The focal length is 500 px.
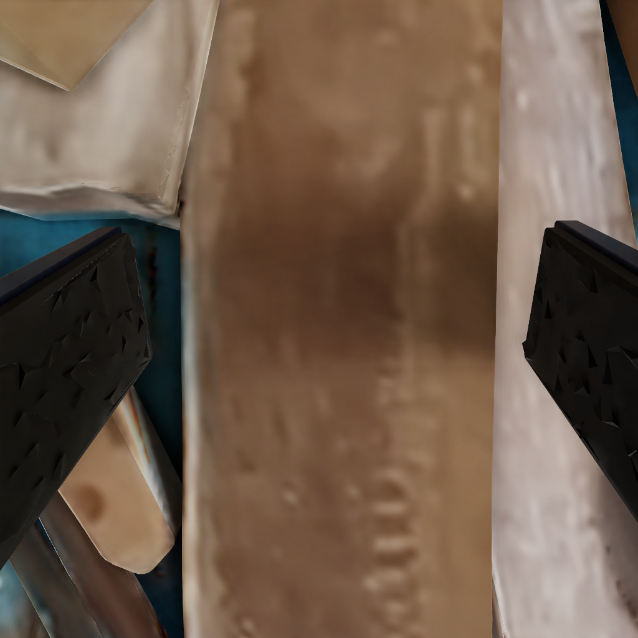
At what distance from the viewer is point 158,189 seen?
0.293 ft

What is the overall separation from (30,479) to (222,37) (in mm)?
85

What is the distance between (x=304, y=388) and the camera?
9.8 cm

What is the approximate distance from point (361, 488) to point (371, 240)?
0.048 metres

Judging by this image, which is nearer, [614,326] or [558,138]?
[614,326]

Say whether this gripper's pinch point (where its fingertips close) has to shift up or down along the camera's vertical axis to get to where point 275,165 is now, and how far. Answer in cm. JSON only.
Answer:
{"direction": "up", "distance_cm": 2.6}

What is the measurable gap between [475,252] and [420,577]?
64mm

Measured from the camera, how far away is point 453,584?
0.096 m

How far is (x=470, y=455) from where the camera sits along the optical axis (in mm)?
95

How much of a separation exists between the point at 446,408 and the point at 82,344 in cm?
6.4

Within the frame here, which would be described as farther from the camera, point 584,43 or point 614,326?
point 584,43

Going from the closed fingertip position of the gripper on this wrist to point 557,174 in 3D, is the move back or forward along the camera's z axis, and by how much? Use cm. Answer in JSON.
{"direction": "forward", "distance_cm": 2.2}

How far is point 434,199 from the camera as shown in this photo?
0.093 metres

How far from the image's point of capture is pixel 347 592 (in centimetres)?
9.8

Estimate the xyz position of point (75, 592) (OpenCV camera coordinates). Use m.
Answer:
(-0.055, 0.062, 0.112)

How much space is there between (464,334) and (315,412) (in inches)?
1.28

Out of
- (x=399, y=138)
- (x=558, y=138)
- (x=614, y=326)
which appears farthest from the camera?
(x=558, y=138)

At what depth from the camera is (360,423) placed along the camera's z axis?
97 millimetres

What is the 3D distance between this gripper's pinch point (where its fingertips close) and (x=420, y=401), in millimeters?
26

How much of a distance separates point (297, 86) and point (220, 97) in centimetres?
1.5

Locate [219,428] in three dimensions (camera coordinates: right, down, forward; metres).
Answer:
(-0.020, 0.022, 0.101)

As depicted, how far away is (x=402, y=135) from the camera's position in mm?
94

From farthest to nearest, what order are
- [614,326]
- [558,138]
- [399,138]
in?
[558,138]
[399,138]
[614,326]

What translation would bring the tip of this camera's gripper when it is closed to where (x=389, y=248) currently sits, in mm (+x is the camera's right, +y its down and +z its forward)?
(11, -9, 3)

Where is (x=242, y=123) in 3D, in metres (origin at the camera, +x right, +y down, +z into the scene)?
(-0.015, -0.038, 0.097)

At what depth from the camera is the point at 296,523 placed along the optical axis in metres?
0.099

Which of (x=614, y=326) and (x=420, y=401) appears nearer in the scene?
(x=614, y=326)
